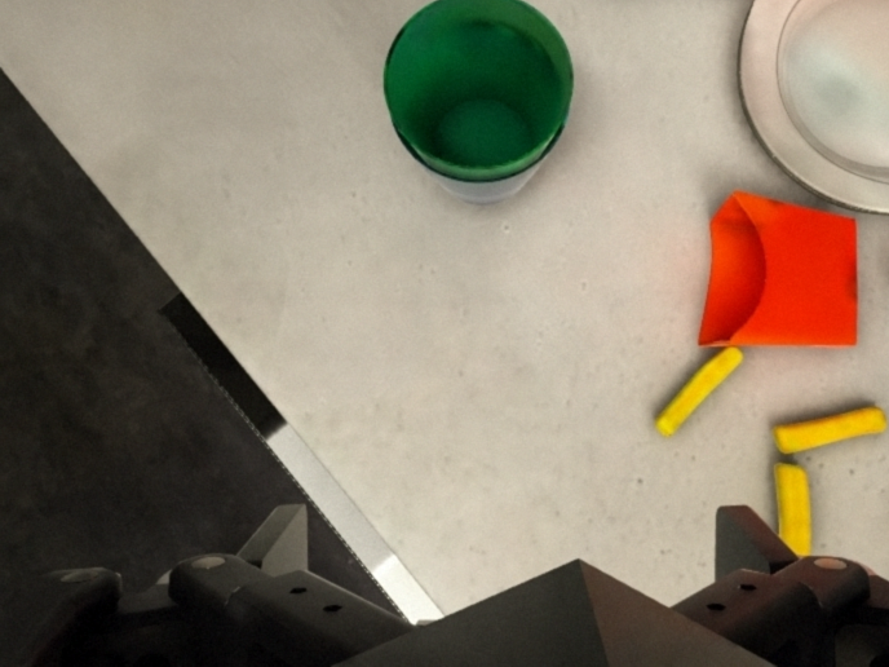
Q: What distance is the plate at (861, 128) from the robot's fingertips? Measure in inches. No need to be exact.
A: 14 inches
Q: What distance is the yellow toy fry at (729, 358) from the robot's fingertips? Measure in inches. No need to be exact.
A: 10 inches
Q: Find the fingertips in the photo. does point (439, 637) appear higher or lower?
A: lower
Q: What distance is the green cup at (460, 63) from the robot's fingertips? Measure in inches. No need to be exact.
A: 11 inches
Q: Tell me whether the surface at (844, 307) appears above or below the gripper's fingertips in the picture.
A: above
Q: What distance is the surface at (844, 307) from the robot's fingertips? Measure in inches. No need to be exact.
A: 11 inches
